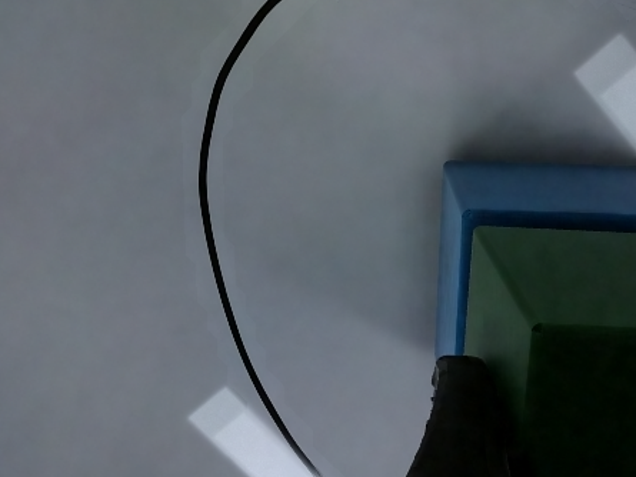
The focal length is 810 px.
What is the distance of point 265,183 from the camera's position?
0.627 ft

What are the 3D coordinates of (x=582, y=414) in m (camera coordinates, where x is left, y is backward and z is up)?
(-0.029, -0.088, -0.020)

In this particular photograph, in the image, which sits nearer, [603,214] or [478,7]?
[603,214]

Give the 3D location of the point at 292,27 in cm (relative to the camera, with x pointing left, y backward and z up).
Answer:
(0.6, -18.2, 4.7)

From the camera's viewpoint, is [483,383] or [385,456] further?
[385,456]

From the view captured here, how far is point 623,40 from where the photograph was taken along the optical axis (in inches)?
6.93

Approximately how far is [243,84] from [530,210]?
77 mm

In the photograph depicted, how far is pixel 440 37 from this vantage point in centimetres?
17.9

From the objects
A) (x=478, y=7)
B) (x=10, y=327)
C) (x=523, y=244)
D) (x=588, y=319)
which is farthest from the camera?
(x=10, y=327)

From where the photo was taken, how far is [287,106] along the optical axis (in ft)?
0.61

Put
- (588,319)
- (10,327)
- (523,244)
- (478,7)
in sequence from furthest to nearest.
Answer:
1. (10,327)
2. (478,7)
3. (523,244)
4. (588,319)

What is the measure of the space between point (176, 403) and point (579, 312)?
138 millimetres

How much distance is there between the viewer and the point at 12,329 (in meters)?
0.21

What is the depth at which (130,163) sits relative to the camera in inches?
7.59

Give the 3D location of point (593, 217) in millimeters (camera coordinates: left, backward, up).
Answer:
(-48, -137, 4)

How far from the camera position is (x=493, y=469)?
86 millimetres

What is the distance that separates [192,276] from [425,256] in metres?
0.06

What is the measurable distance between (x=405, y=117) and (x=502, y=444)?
0.11 m

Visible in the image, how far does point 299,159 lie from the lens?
18.9cm

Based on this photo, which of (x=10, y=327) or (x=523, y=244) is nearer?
(x=523, y=244)

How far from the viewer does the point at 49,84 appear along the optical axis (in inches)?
7.48

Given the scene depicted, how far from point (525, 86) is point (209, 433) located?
11.6 centimetres

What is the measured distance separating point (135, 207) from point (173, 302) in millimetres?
25
